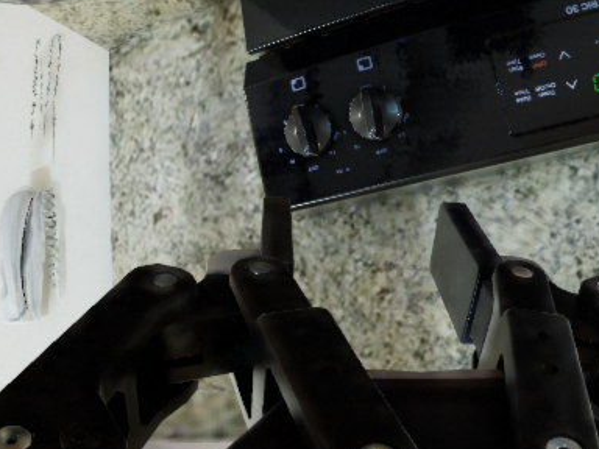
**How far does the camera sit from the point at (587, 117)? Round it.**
About 21 in.

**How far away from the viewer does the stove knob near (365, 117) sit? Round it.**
About 23 in.

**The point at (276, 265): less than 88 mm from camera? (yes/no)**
No.

